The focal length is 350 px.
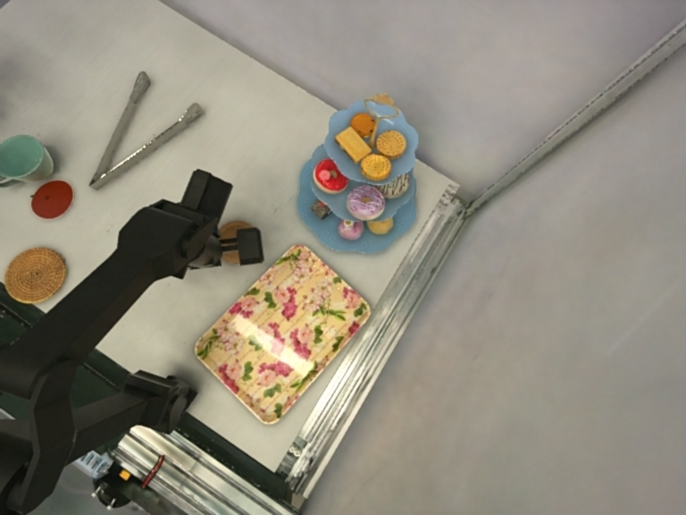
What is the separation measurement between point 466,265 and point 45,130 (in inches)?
36.18

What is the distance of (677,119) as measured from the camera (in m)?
0.293

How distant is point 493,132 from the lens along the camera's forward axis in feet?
2.087

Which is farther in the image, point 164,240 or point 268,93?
point 268,93

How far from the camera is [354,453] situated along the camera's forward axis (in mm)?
568

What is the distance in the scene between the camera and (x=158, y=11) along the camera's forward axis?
32.95 inches

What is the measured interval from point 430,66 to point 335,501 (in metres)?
0.712

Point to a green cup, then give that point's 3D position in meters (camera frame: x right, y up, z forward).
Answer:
(13, 164), at (-0.662, 0.188, 0.695)

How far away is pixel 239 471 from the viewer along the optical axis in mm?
649

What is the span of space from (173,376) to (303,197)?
17.02 inches

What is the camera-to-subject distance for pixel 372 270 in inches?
28.89

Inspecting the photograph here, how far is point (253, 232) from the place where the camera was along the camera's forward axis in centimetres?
58.2

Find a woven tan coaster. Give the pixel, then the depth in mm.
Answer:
(29,273), 670 mm

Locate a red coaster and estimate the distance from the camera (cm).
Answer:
(55, 204), 70.9 cm

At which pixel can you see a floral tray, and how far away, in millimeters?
(271, 355), 675 millimeters

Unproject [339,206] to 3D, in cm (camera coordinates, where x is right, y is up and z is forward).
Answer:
(-0.6, 9.4, 64.6)

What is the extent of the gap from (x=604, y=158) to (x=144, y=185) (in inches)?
31.26

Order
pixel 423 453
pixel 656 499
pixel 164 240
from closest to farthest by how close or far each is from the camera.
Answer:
pixel 656 499 → pixel 423 453 → pixel 164 240

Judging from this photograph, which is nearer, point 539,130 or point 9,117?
point 539,130

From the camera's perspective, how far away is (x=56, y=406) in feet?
0.938

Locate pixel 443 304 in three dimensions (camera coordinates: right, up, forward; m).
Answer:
(0.176, -0.082, 0.605)
